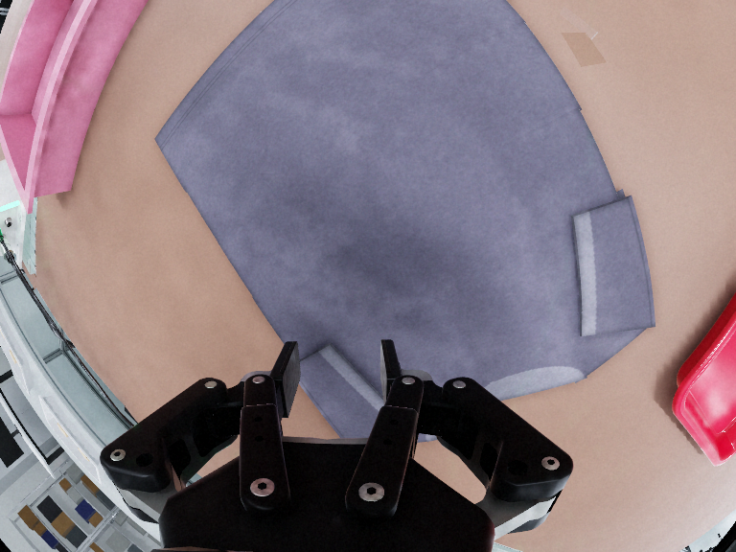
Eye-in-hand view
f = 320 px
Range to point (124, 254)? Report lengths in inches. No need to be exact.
~12 in
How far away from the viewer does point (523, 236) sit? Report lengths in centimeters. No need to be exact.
~21 cm
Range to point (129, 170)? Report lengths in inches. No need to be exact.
~11 in
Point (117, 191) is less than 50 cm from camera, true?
Yes
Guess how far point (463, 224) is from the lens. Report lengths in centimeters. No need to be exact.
~22 cm
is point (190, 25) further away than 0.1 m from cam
Yes
